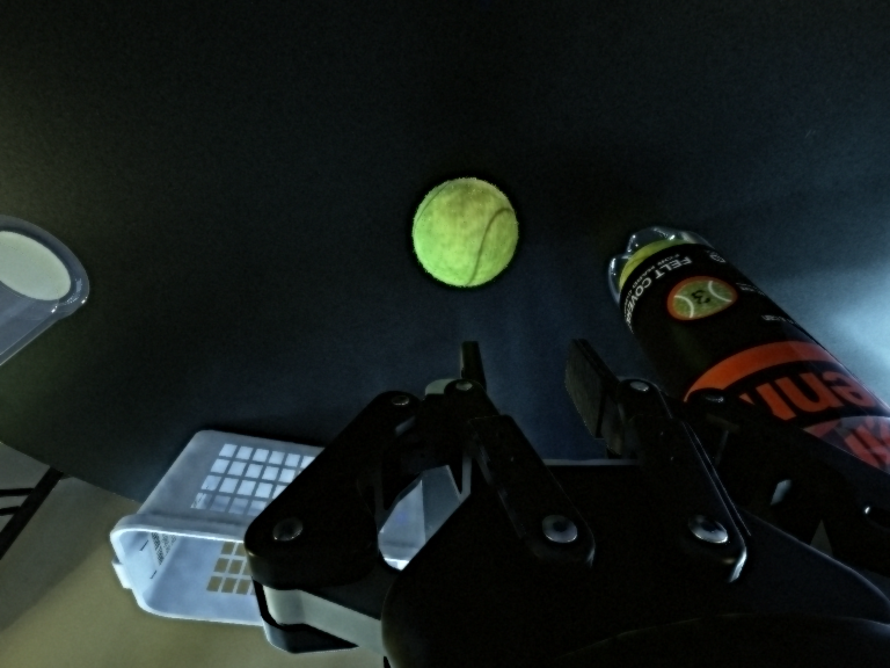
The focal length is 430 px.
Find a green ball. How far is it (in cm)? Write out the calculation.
Location: (479, 231)
Edges: (456, 285), (474, 178)
Size in pixels = sqrt((474 - 456)**2 + (285 - 178)**2) = 109 px
Real size ~ 6.6 cm
Distance from the camera = focal length * real size / size in pixels = 430 * 6.6 / 109 = 26.0 cm
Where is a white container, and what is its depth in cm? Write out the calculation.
Location: (235, 465)
Edges: (173, 618), (236, 433)
Size in pixels = sqrt((236 - 173)**2 + (618 - 433)**2) = 195 px
Real size ~ 21.4 cm
Distance from the camera = focal length * real size / size in pixels = 430 * 21.4 / 195 = 47.2 cm
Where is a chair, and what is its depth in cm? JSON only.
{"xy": [8, 539], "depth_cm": 71.1}
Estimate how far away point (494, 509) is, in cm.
8.5
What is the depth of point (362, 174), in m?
0.290
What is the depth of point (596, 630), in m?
0.063
